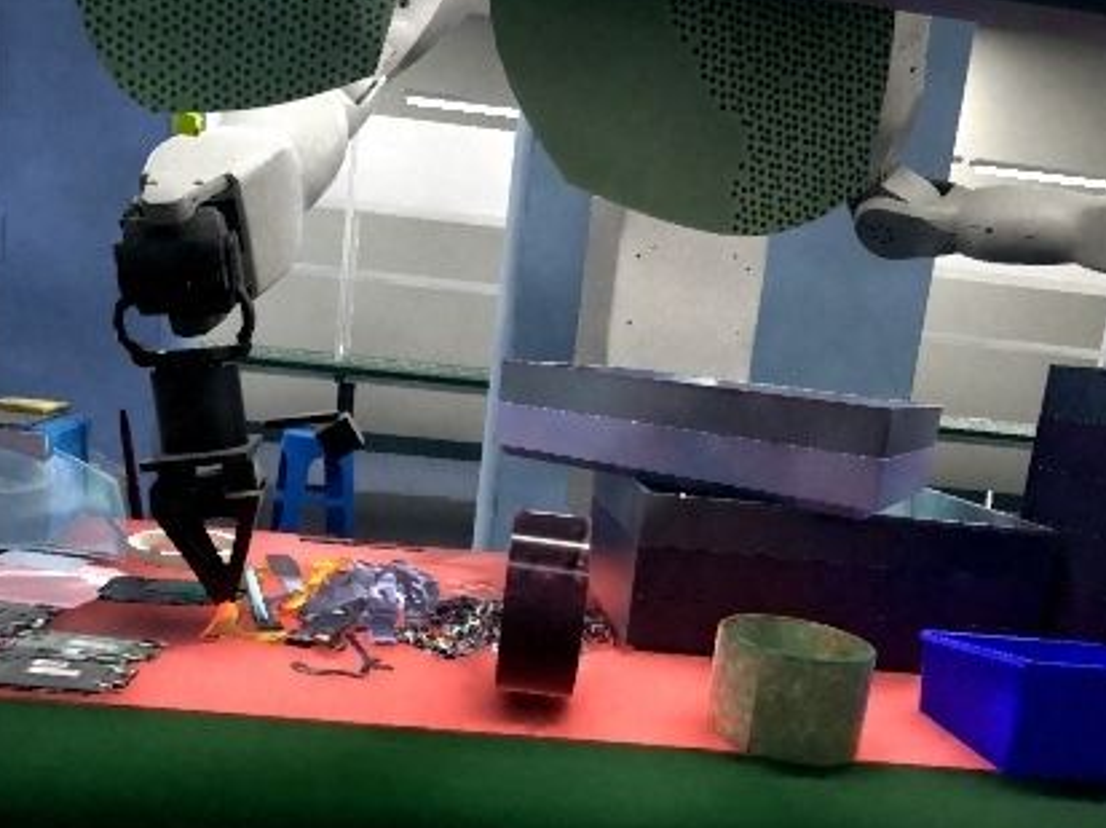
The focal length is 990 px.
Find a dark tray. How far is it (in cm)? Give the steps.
Position in the image: (587, 443)
Endpoints: (492, 440), (926, 487)
Span in the image = sqrt((926 - 492)^2 + (487 - 440)^2) = 437 px
Actual span: about 35.0 cm
Distance = focal length * actual span / span in the image = 990 * 35.0 / 437 = 79.3 cm
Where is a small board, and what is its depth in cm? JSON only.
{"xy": [183, 590], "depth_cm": 67.0}
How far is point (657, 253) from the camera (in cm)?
115.3
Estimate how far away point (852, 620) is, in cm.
72.7
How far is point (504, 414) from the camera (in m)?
0.823
